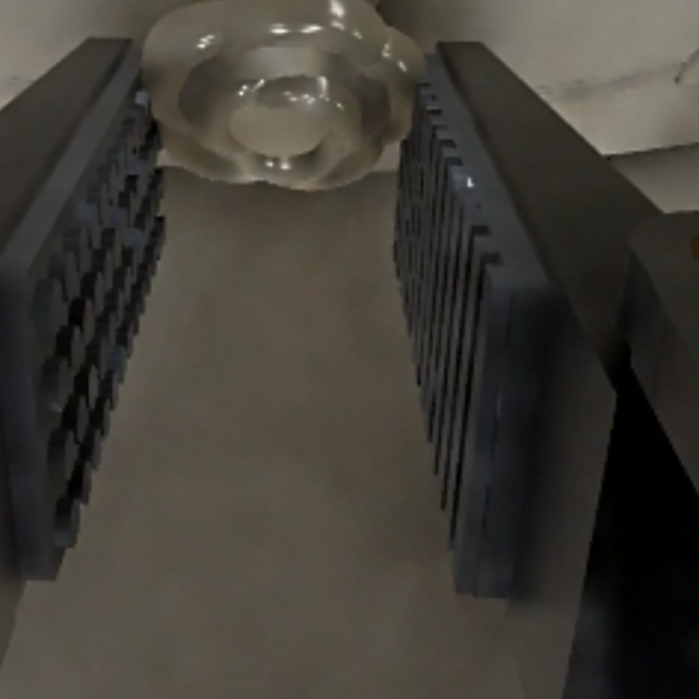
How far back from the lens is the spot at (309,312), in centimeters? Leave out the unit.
13.2
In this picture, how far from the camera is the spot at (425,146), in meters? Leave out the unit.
0.087
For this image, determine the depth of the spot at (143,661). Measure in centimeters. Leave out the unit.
11.5
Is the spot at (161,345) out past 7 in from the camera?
No.
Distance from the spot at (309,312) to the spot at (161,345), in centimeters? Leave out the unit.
1.9
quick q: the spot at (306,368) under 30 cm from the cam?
Yes.
